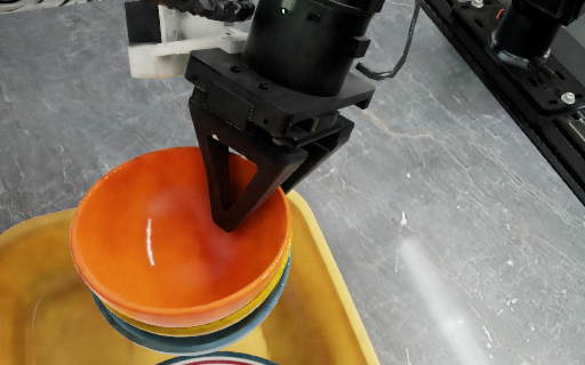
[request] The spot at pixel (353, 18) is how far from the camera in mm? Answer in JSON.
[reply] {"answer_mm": 256}
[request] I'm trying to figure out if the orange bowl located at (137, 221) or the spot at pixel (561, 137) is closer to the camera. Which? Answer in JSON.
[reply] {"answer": "orange bowl located at (137, 221)"}
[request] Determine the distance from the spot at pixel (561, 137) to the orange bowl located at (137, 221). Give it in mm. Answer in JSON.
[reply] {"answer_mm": 488}
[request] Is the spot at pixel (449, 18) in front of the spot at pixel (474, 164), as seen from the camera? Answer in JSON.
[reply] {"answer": false}
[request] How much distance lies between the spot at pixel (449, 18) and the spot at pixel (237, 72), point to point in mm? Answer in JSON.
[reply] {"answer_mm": 539}
